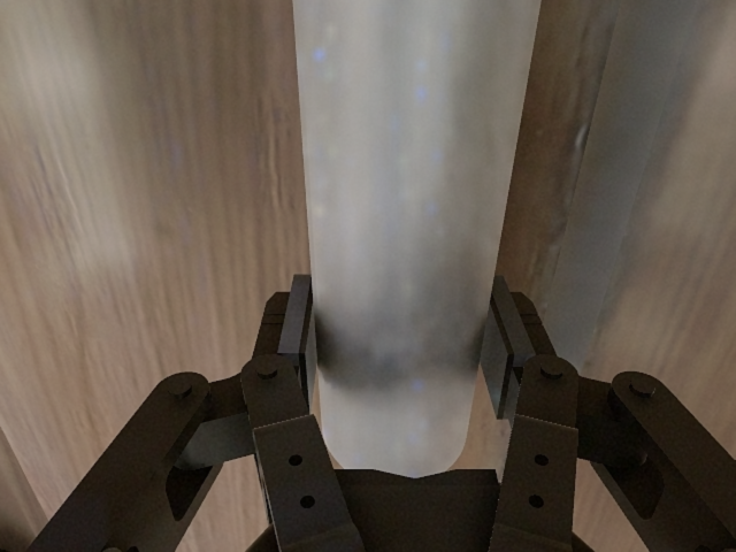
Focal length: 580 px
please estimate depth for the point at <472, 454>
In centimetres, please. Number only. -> 24.1
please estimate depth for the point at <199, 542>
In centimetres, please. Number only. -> 33.5
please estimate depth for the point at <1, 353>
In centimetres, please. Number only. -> 27.3
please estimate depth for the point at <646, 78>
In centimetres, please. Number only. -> 14.6
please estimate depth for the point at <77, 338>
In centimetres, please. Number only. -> 25.5
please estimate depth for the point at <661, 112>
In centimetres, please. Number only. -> 15.0
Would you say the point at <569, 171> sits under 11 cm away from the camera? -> no
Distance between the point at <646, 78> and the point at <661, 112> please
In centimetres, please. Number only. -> 1.0
